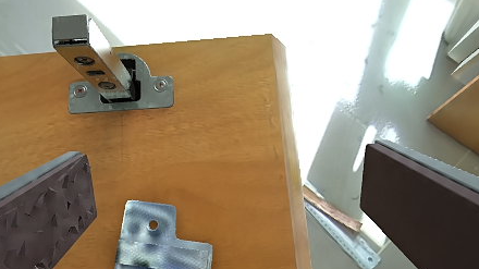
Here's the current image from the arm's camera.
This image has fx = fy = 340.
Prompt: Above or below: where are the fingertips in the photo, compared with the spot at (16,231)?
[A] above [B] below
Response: [A]

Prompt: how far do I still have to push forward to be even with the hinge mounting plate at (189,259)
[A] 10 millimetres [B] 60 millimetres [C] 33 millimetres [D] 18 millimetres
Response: [B]

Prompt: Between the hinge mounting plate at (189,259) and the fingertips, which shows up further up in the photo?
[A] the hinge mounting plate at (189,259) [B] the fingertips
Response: [B]

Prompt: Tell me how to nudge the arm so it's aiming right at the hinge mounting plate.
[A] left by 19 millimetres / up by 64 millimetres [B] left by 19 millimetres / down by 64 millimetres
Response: [B]

